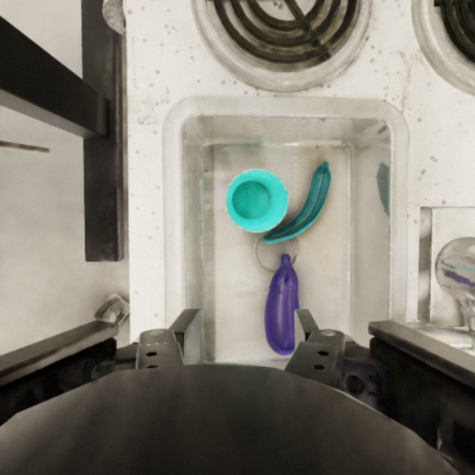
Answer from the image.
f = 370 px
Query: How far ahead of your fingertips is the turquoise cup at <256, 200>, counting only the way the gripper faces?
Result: 6.7 inches.
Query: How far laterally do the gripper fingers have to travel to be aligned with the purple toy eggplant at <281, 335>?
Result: 0.9 inches to the right.
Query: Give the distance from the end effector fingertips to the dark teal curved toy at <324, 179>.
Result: 7.5 inches.
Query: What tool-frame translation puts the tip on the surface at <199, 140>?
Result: 1.9 inches to the left, 4.5 inches up, 6.0 inches forward.
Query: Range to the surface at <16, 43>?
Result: 16.7 inches.
